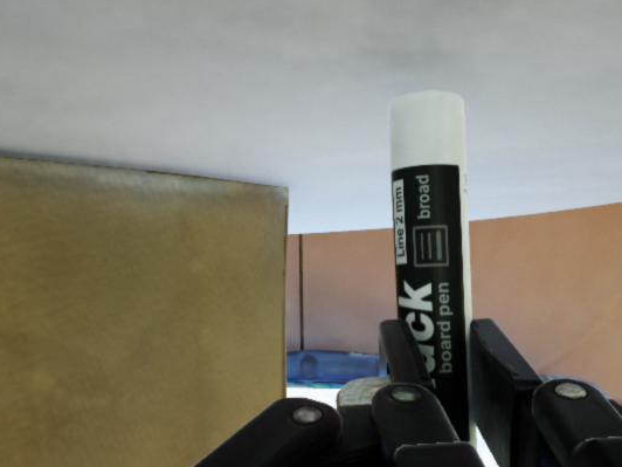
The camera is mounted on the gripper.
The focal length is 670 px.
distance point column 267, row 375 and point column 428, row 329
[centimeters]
approx 26.0 cm
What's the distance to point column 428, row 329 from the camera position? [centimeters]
Point column 428, row 329 sits about 15.5 cm away.
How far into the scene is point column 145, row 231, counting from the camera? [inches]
13.1 in.
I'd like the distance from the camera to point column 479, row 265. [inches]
It's about 67.8 in away.
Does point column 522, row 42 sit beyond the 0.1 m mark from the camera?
Yep.
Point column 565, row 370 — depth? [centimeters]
166.8 cm, roughly.
